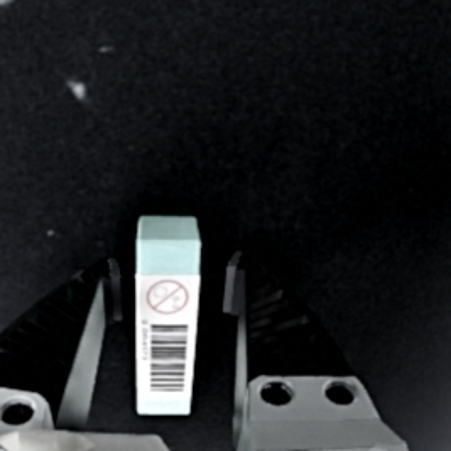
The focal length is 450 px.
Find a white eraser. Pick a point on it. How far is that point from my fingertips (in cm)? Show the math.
Where the fingertips would meet: at (183, 273), depth: about 11.9 cm
White eraser: at (163, 298), depth: about 10.7 cm
Forward = object depth - fingertip depth = 10.7 - 11.9 = -1.2 cm
Right of the fingertips: about -0.6 cm
Down from the fingertips: about 0.4 cm
Distance = sqrt(forward^2 + right^2 + down^2) = sqrt((-1.2)^2 + (-0.6)^2 + 0.4^2) = 1.4 cm
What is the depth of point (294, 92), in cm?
10.7
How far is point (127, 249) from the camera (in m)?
0.12
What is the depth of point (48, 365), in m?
0.07
